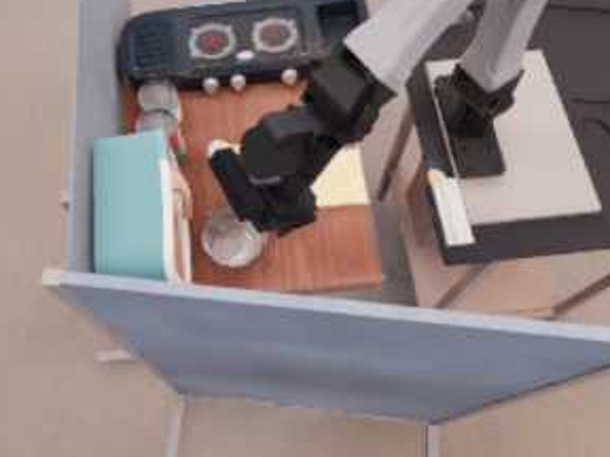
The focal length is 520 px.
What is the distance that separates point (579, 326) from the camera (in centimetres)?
58.4

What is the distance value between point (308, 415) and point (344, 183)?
30.88 inches

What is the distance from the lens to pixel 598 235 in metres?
0.862

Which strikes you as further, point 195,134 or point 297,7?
point 297,7

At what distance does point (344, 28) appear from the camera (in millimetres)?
1002

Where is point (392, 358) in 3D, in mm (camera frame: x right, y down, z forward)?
(119, 188, 748)

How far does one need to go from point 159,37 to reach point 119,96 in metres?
0.127

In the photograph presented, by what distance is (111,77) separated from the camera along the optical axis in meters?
0.895

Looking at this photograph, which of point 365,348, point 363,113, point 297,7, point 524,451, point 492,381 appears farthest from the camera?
point 524,451

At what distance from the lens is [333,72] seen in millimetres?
572

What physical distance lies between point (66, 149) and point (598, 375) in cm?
163.4

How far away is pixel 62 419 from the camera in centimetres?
133.6

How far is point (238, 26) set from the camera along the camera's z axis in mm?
960

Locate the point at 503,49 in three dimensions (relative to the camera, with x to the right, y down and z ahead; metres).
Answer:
(0.235, -0.215, 0.696)

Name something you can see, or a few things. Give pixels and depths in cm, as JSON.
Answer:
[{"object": "dark blue toy stove", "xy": [306, 34], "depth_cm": 95.1}]

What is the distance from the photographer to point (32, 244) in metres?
1.561

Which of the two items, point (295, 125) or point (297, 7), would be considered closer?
point (295, 125)

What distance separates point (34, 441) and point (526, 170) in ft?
4.420
